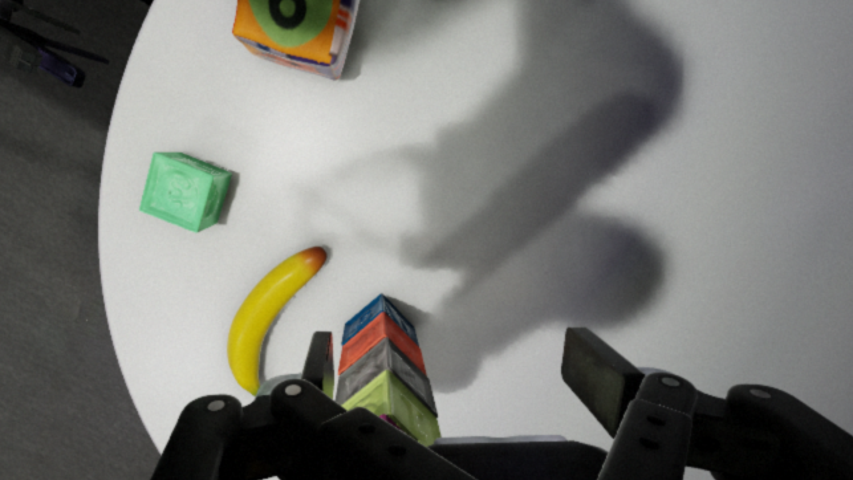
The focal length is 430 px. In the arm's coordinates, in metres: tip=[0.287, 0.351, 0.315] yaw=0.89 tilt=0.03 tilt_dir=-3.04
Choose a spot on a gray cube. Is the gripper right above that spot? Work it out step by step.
Gray cube: at (368, 373)
Where the gripper would land: (400, 224)
Error right in the picture ≈ -0.033 m
Error up in the picture ≈ -0.087 m
Picture right, in the arm's axes = (cos(yaw), sin(yaw)) = (cos(0.89), sin(0.89)) = (0.629, 0.777)
Picture up, in the arm's axes = (-sin(yaw), cos(yaw)) = (-0.777, 0.629)
Move = error right · picture right + error up · picture up = -0.033 · (0.629, 0.777) + (-0.087) · (-0.777, 0.629) = (0.047, -0.080) m
Target = tip + move = (0.287, 0.351) + (0.047, -0.080) = (0.334, 0.271) m
Distance to move = √(0.047² + (-0.080)²) = 0.093 m
Lined up (within 0.02 m)? 0.093 ≥ 0.02, so no
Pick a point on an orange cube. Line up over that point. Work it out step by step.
Orange cube: at (380, 332)
Where the gripper would land: (400, 224)
Error right in the picture ≈ -0.023 m
Error up in the picture ≈ -0.077 m
Picture right, in the arm's axes = (cos(yaw), sin(yaw)) = (cos(0.89), sin(0.89)) = (0.629, 0.777)
Picture up, in the arm's axes = (-sin(yaw), cos(yaw)) = (-0.777, 0.629)
Move = error right · picture right + error up · picture up = -0.023 · (0.629, 0.777) + (-0.077) · (-0.777, 0.629) = (0.045, -0.066) m
Target = tip + move = (0.287, 0.351) + (0.045, -0.066) = (0.332, 0.285) m
Distance to move = √(0.045² + (-0.066)²) = 0.080 m
Lined up before moving (within 0.02 m)? 0.080 ≥ 0.02, so no
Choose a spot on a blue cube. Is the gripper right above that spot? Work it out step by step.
Blue cube: at (401, 320)
Where the gripper would land: (400, 224)
Error right in the picture ≈ 0.000 m
Error up in the picture ≈ -0.095 m
Picture right, in the arm's axes = (cos(yaw), sin(yaw)) = (cos(0.89), sin(0.89)) = (0.629, 0.777)
Picture up, in the arm's axes = (-sin(yaw), cos(yaw)) = (-0.777, 0.629)
Move = error right · picture right + error up · picture up = 0.000 · (0.629, 0.777) + (-0.095) · (-0.777, 0.629) = (0.074, -0.060) m
Target = tip + move = (0.287, 0.351) + (0.074, -0.060) = (0.361, 0.291) m
Distance to move = √(0.074² + (-0.060)²) = 0.095 m
Lined up (within 0.02 m)? 0.095 ≥ 0.02, so no
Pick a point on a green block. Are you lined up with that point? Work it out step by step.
Green block: at (194, 199)
Where the gripper would land: (400, 224)
Error right in the picture ≈ -0.183 m
Error up in the picture ≈ 0.035 m
Picture right, in the arm's axes = (cos(yaw), sin(yaw)) = (cos(0.89), sin(0.89)) = (0.629, 0.777)
Picture up, in the arm's axes = (-sin(yaw), cos(yaw)) = (-0.777, 0.629)
Move = error right · picture right + error up · picture up = -0.183 · (0.629, 0.777) + 0.035 · (-0.777, 0.629) = (-0.142, -0.120) m
Target = tip + move = (0.287, 0.351) + (-0.142, -0.120) = (0.145, 0.231) m
Distance to move = √((-0.142)² + (-0.120)²) = 0.186 m
Lined up (within 0.02 m)? 0.186 ≥ 0.02, so no
